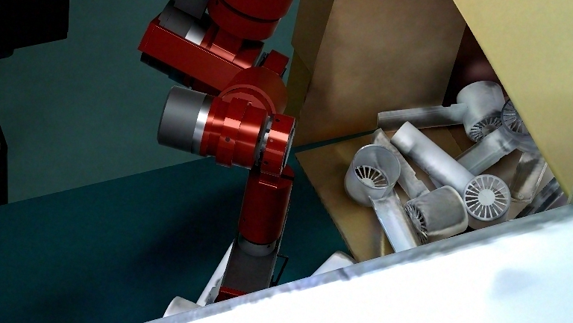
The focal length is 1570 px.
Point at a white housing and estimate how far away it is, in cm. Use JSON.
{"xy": [401, 237], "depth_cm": 181.6}
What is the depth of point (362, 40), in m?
1.751
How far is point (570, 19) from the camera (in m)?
1.505
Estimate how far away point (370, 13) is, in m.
1.712
